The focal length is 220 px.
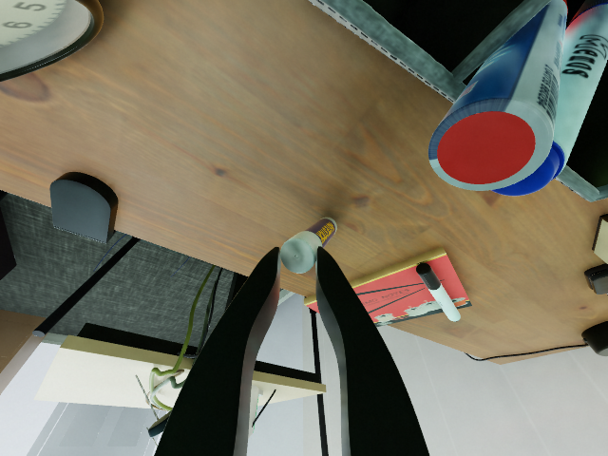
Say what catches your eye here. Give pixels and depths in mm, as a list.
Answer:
- black rounded slab [85,193]: 163 mm
- marker [498,134]: 35 mm

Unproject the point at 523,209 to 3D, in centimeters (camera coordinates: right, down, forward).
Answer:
(19.4, -1.6, 19.5)

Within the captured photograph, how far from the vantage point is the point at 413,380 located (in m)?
0.748

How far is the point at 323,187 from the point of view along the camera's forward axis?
176 mm

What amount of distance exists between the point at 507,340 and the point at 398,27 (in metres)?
0.582

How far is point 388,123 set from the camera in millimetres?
142

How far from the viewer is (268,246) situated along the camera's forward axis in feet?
0.740

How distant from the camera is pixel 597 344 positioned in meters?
0.381

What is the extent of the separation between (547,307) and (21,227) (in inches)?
84.55

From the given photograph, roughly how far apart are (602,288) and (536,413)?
0.469m

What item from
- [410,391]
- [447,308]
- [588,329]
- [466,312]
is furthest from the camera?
[410,391]

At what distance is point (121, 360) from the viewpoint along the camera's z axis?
383 mm

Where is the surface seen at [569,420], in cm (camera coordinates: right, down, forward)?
(56.9, 41.2, 47.4)

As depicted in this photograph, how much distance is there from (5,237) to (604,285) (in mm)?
2140

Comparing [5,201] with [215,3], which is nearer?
[215,3]

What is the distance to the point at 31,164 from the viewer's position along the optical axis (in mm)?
159

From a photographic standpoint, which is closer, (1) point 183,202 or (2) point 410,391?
(1) point 183,202

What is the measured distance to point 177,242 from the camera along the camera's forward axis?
0.220 meters
